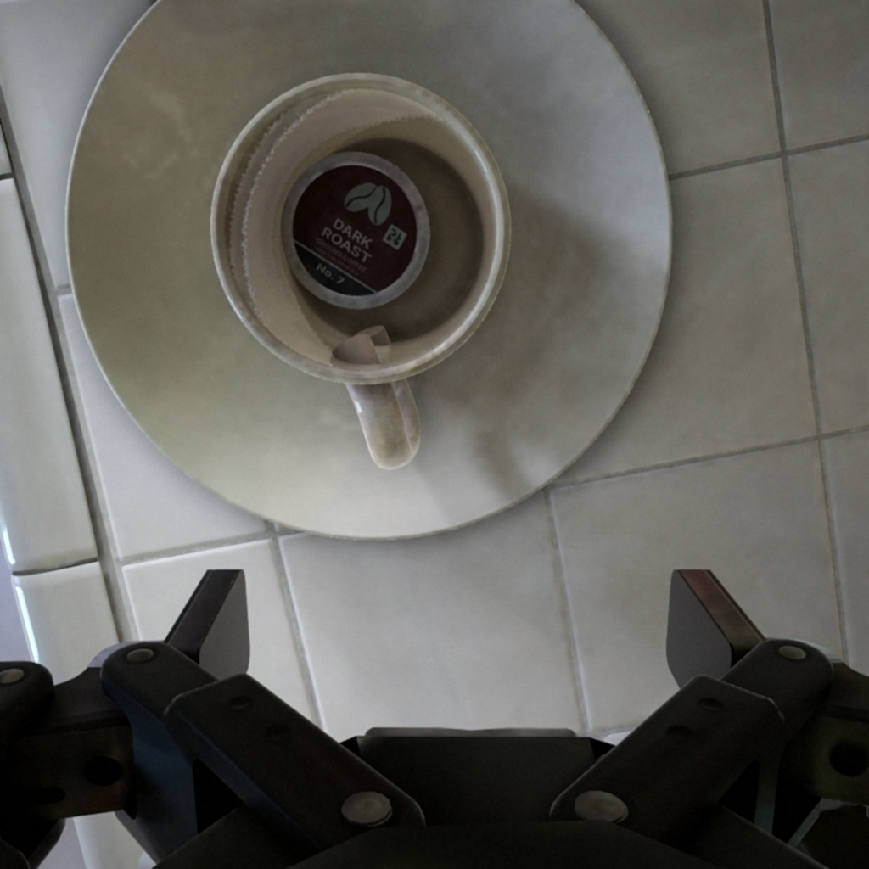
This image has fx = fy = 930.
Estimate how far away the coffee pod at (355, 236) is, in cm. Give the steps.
Actual span ≈ 4.9 cm
Edges: (355, 152), (355, 308)
Apparent span = 308 - 152 = 156 px
Depth = focal length × actual span / apparent span = 930 × 4.9 / 156 = 29.2 cm
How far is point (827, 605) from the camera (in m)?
0.385
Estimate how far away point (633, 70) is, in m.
0.348
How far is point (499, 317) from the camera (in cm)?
35.7
